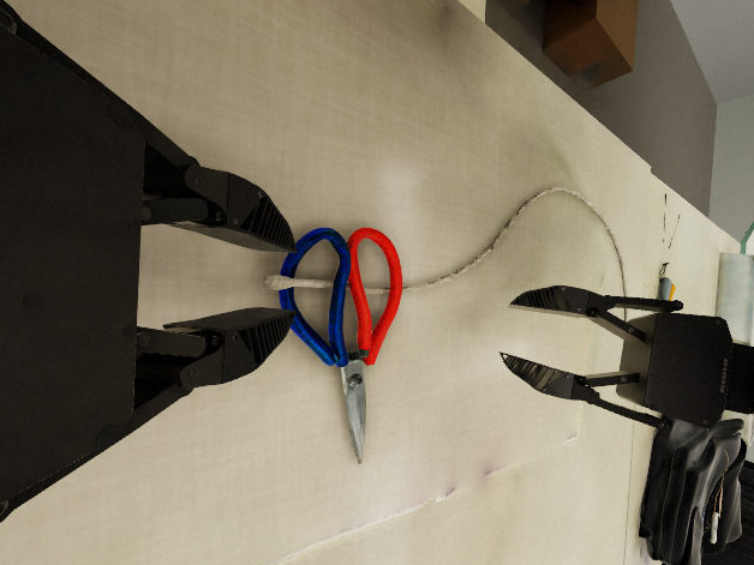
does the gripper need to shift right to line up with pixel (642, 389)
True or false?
True.
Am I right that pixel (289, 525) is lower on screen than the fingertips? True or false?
True.
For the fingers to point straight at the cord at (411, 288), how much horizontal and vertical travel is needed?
Right by 7.2 centimetres, then down by 0.6 centimetres.
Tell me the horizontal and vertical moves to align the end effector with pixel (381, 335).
Right by 5.0 centimetres, then down by 4.5 centimetres.
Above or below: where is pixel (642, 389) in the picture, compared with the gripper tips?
Below.
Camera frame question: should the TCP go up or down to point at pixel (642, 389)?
Down.
